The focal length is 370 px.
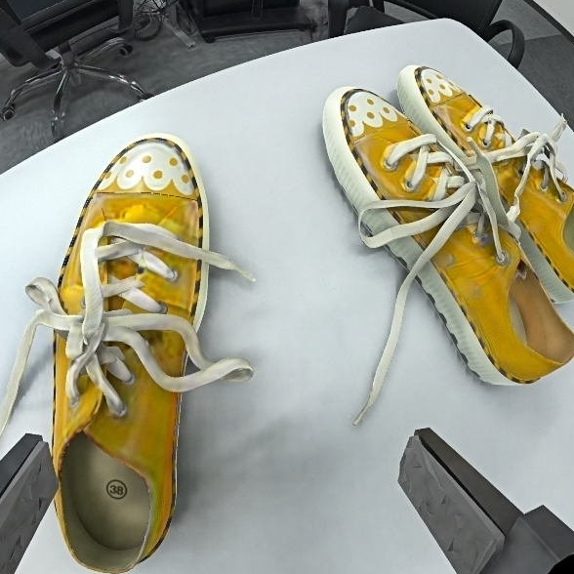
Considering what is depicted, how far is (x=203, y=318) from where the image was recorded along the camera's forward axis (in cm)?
21.5

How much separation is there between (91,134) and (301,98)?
179 millimetres

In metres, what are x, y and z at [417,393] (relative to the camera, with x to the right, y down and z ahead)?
(0.087, 0.069, 0.226)

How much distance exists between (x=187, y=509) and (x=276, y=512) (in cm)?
5.1

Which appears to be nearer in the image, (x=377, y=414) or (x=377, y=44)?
(x=377, y=414)

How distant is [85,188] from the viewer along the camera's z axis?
0.745 ft

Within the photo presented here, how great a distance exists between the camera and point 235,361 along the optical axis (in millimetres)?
167

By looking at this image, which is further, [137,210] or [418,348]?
[418,348]

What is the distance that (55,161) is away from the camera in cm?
23.0

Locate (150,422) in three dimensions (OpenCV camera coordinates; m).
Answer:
(-0.058, 0.061, 0.149)

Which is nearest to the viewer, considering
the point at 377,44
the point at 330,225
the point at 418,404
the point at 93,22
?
the point at 418,404

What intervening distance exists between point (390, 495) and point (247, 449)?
0.097 m

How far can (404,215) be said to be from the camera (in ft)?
0.730

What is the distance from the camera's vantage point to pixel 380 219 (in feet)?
0.762

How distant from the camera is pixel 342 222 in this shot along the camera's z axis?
0.256 meters

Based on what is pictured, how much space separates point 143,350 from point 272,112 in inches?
8.76

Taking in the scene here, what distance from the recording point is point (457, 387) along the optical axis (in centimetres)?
23.3

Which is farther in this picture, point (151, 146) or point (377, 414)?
point (377, 414)

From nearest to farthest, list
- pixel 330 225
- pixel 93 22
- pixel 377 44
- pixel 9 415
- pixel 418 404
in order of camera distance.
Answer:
1. pixel 9 415
2. pixel 418 404
3. pixel 330 225
4. pixel 377 44
5. pixel 93 22

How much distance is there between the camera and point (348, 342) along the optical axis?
0.749ft

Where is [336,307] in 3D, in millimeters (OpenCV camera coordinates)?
(32, 13, 234)

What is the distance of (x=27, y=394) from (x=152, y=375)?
10.7cm

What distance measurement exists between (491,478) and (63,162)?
39.5 cm
